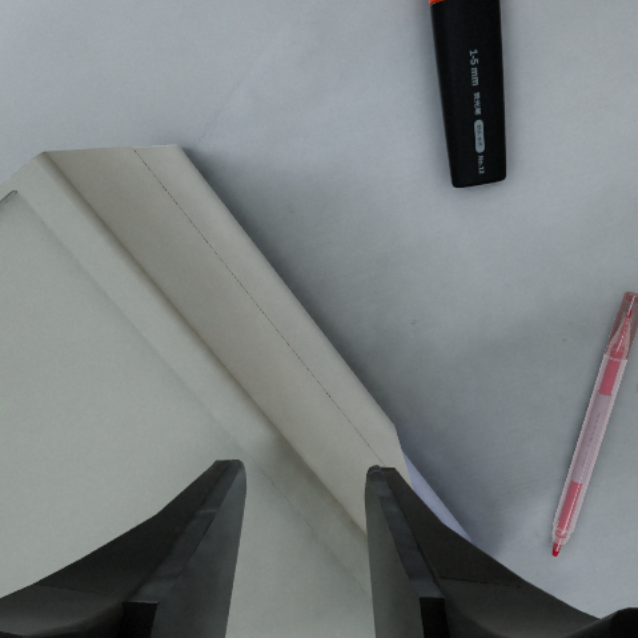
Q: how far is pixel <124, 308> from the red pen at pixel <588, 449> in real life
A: 26.3 centimetres
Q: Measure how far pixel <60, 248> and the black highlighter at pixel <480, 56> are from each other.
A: 19.8 centimetres
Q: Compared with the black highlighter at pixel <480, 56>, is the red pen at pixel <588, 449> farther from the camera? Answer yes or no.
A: yes
